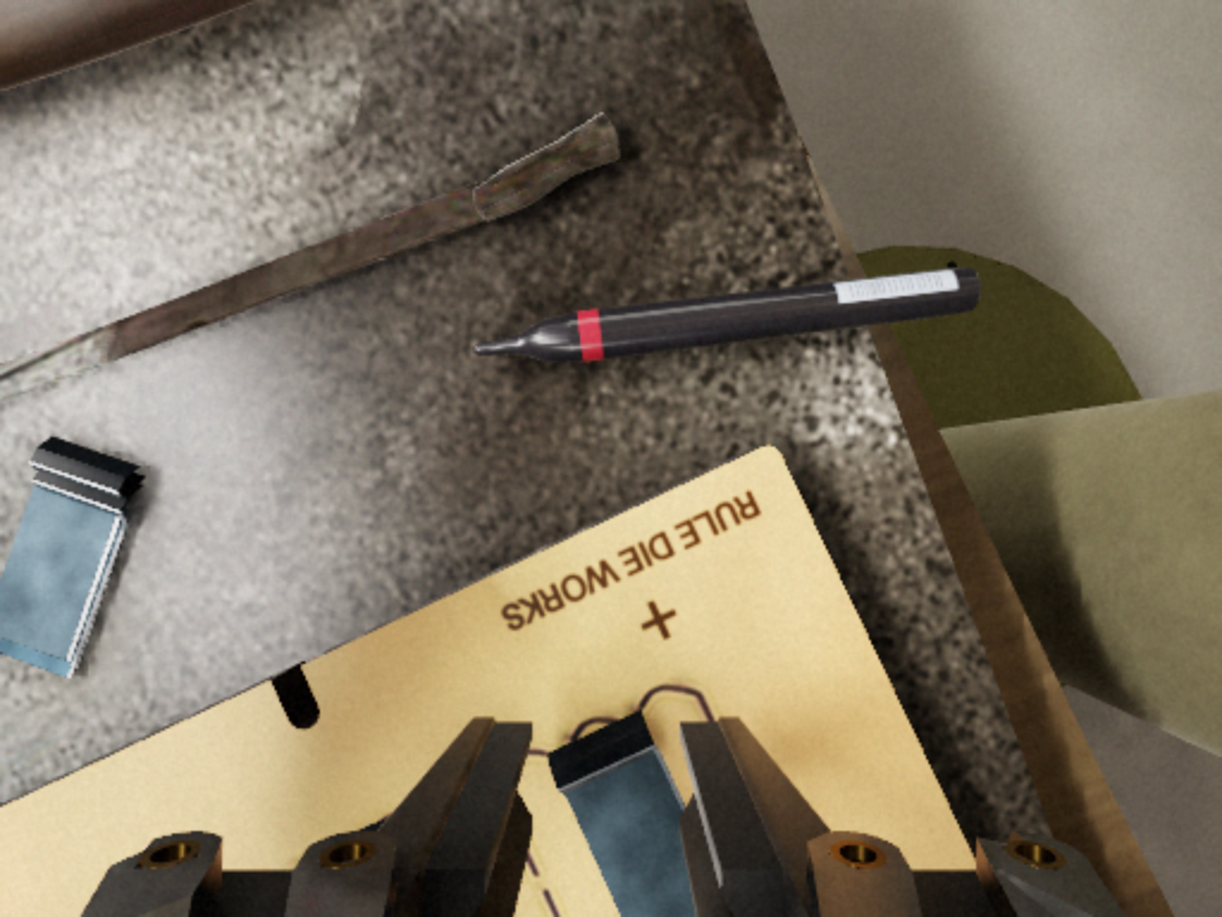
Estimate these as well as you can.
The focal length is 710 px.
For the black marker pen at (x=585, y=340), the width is 1.2 cm.
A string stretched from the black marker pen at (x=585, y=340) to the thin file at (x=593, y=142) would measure 4.9 cm.
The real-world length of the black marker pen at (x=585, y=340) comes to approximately 12.4 cm.
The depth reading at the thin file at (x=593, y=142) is 17.5 cm.
